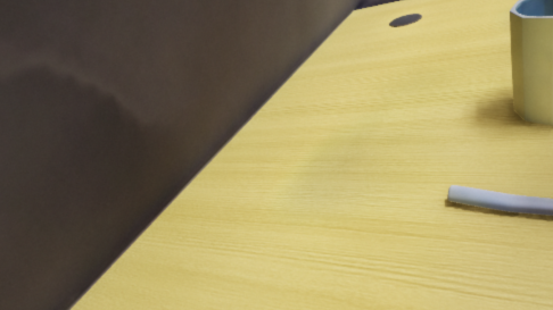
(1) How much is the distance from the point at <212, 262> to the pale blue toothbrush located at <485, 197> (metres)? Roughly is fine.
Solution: Around 0.24 meters.
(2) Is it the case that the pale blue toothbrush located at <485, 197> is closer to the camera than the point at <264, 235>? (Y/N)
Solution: Y.
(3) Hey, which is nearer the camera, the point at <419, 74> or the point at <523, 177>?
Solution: The point at <523, 177>.
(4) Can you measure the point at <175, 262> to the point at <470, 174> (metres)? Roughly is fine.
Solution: Around 0.29 meters.
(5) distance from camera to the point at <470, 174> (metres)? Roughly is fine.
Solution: Around 0.38 meters.
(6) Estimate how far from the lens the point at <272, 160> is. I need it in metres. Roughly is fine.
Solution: Around 0.51 meters.
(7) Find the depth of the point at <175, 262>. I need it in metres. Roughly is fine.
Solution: Around 0.40 meters.
